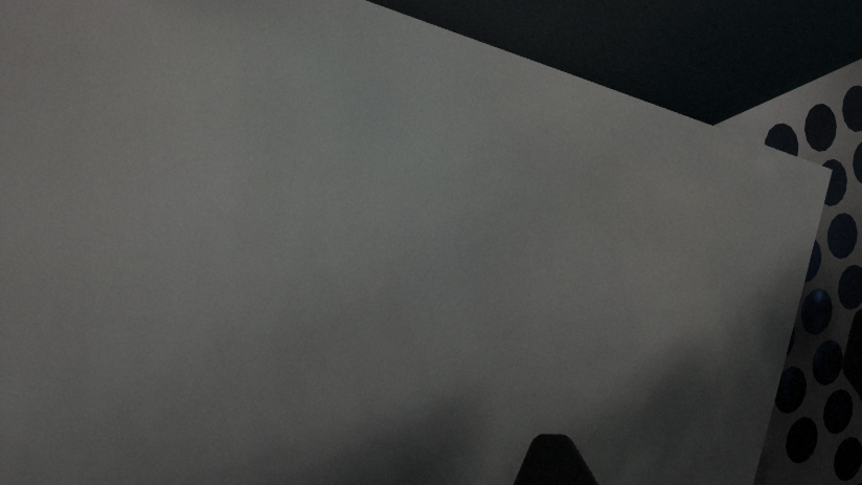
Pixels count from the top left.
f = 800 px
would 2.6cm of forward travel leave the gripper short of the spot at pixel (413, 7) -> yes
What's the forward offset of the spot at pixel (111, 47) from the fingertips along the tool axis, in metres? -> 0.017m
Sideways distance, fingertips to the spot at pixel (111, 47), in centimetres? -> left: 5.4cm
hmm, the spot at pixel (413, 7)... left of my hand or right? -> left
